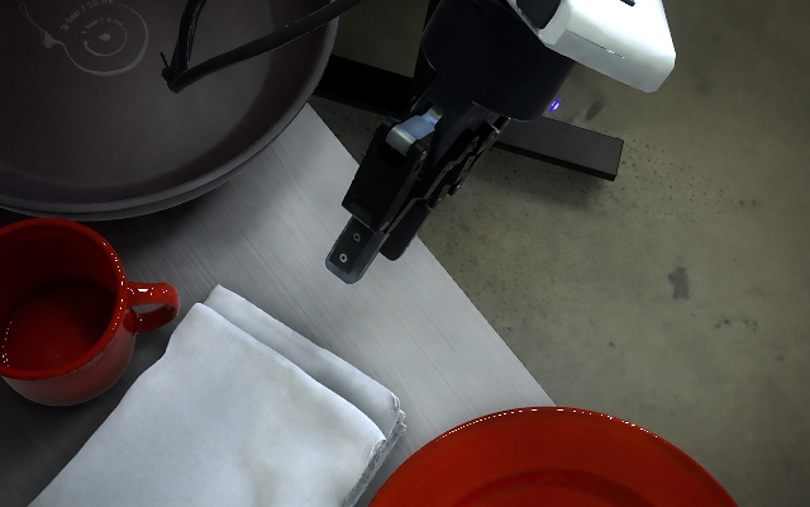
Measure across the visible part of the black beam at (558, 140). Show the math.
Physical size ≈ 7.2 cm
Opposite edges: (552, 164), (564, 122)
Size in pixels = √((564 − 552)² + (164 − 122)²) = 44 px
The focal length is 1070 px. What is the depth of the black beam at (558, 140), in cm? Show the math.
Depth = focal length × physical size / size in pixels = 1070 × 7.2 / 44 = 175.1 cm
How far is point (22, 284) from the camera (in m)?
0.63
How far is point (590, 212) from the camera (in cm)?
175.7
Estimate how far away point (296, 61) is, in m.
0.72
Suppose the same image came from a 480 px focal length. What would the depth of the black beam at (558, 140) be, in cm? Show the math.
Depth = focal length × physical size / size in pixels = 480 × 7.2 / 44 = 78.5 cm
